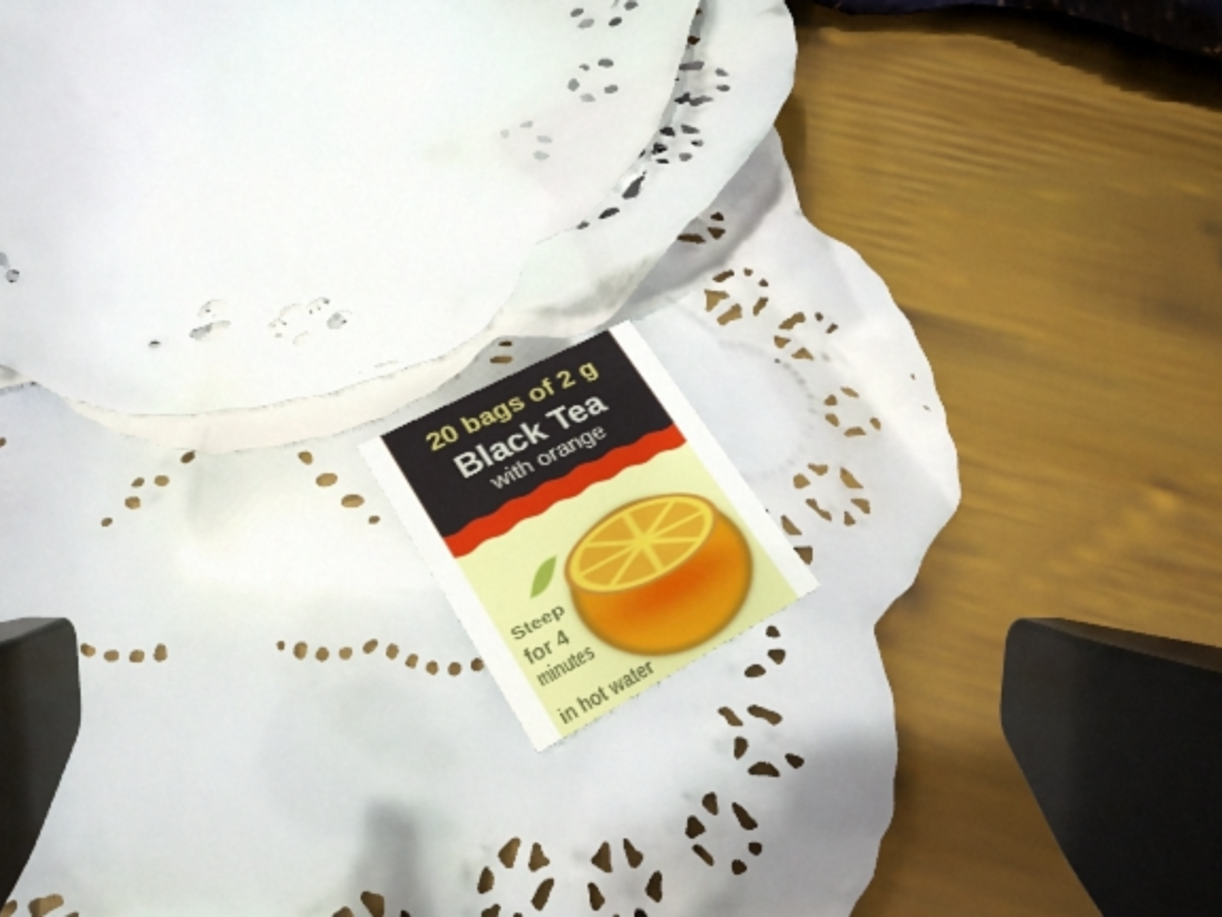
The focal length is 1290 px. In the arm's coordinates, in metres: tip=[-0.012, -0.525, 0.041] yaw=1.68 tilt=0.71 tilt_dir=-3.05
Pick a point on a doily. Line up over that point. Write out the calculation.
Doily: at (754, 32)
Going straight down, the gripper lands at: (507, 879)
Error right in the image ≈ 0.047 m
Error up in the image ≈ 0.154 m
Image right, in the arm's axes = (cos(yaw), sin(yaw)) = (cos(1.68), sin(1.68)) = (-0.109, 0.994)
Image up, in the arm's axes = (-sin(yaw), cos(yaw)) = (-0.994, -0.109)
Move = error right × image right + error up × image up = 0.047 × (-0.109, 0.994) + 0.154 × (-0.994, -0.109) = (-0.158, 0.030) m
Goal = tip + move = (-0.012, -0.525) + (-0.158, 0.030) = (-0.170, -0.495) m
Distance to move = √((-0.158)² + 0.030²) = 0.161 m
Lined up before moving (within 0.02 m)? 0.161 ≥ 0.02, so no
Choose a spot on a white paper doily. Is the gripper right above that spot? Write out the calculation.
White paper doily: at (410, 814)
Going straight down, the gripper lands at: (507, 879)
Error right in the image ≈ -0.014 m
Error up in the image ≈ 0.010 m
Image right, in the arm's axes = (cos(yaw), sin(yaw)) = (cos(1.68), sin(1.68)) = (-0.109, 0.994)
Image up, in the arm's axes = (-sin(yaw), cos(yaw)) = (-0.994, -0.109)
Move = error right × image right + error up × image up = -0.014 × (-0.109, 0.994) + 0.010 × (-0.994, -0.109) = (-0.008, -0.015) m
Goal = tip + move = (-0.012, -0.525) + (-0.008, -0.015) = (-0.020, -0.540) m
Distance to move = √((-0.008)² + (-0.015)²) = 0.017 m
Lined up (within 0.02 m)? 0.017 < 0.02, so yes
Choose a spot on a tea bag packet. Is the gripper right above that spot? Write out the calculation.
Tea bag packet: at (590, 474)
Going straight down, the gripper lands at: (507, 879)
Error right in the image ≈ 0.014 m
Error up in the image ≈ 0.067 m
Image right, in the arm's axes = (cos(yaw), sin(yaw)) = (cos(1.68), sin(1.68)) = (-0.109, 0.994)
Image up, in the arm's axes = (-sin(yaw), cos(yaw)) = (-0.994, -0.109)
Move = error right × image right + error up × image up = 0.014 × (-0.109, 0.994) + 0.067 × (-0.994, -0.109) = (-0.068, 0.007) m
Goal = tip + move = (-0.012, -0.525) + (-0.068, 0.007) = (-0.080, -0.518) m
Distance to move = √((-0.068)² + 0.007²) = 0.068 m
Lined up (within 0.02 m)? 0.068 ≥ 0.02, so no
